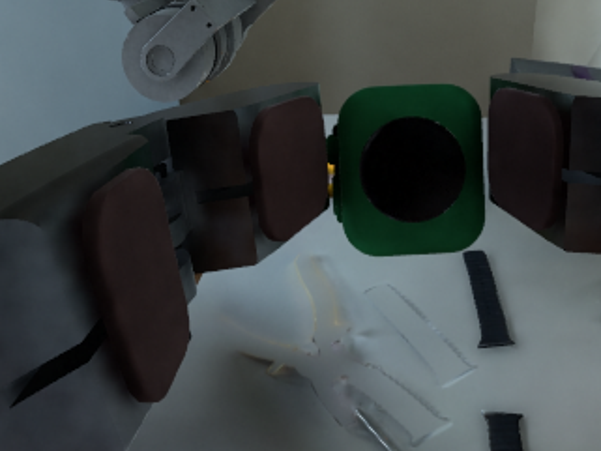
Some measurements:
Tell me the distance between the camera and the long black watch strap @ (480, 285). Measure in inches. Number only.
19.5
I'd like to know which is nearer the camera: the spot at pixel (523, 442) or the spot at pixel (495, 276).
spot at pixel (523, 442)
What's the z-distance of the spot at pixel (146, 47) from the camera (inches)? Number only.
18.5
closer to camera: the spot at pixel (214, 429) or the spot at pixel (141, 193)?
spot at pixel (141, 193)
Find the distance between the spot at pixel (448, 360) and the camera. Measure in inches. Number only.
17.0
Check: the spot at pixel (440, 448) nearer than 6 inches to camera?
no
